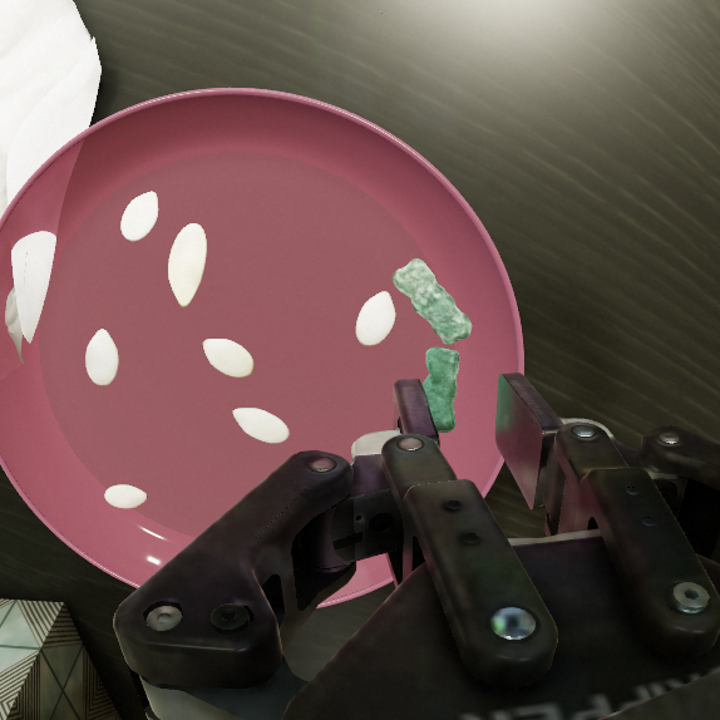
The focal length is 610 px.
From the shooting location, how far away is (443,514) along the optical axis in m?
0.09

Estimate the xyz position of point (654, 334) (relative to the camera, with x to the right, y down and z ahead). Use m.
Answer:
(0.111, -0.010, 0.212)

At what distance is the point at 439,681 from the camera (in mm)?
68

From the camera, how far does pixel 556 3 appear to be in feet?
0.56

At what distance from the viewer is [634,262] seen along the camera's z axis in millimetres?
203

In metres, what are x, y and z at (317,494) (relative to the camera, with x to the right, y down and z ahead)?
(-0.007, 0.024, 0.108)

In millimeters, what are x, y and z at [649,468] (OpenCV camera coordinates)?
(62, 22, 119)

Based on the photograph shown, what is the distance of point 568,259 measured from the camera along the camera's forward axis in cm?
20.1

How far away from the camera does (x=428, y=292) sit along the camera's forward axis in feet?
0.62

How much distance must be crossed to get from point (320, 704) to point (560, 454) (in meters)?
0.08

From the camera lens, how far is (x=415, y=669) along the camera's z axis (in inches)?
2.75

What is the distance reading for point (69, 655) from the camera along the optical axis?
0.23 metres

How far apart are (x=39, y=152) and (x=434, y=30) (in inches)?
5.13

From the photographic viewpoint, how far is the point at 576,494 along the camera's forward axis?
10.9 cm
